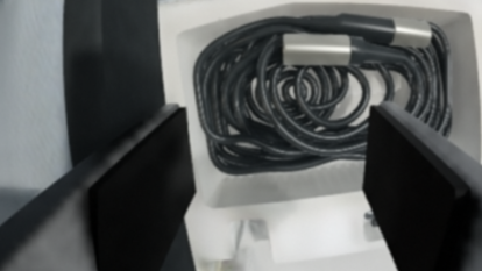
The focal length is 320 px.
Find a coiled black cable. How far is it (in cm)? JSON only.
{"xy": [381, 52], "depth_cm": 17.3}
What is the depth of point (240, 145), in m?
0.221
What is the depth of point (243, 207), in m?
0.186
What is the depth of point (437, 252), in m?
0.045
